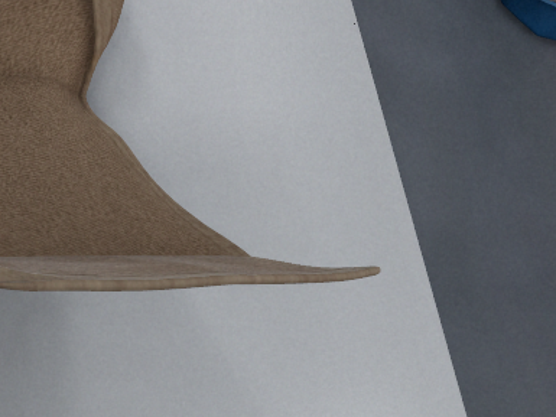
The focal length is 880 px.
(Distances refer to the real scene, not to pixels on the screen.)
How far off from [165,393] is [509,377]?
138.8 centimetres

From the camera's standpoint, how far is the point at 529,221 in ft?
6.288

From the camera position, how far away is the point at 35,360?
0.431 metres

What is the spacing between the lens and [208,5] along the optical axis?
56.5cm

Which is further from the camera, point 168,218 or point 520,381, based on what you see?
point 520,381

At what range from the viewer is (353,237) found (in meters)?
0.567

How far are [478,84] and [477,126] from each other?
0.108m

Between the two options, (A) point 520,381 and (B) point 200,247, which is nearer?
(B) point 200,247

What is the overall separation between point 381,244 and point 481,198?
1.328m

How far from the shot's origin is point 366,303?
1.823ft

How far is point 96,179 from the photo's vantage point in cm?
41.4

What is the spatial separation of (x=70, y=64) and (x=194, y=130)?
9.0cm

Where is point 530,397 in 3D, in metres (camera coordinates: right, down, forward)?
(0.496, 0.373, 1.747)

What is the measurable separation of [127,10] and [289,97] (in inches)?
4.64

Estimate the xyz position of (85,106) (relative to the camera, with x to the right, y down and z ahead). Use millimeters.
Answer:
(-103, -55, 472)

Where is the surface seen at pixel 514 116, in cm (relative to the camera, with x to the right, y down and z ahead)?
(52.6, -20.5, 200.6)

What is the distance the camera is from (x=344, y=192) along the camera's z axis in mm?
576

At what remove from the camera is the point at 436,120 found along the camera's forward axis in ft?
6.103

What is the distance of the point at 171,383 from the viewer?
1.530 feet
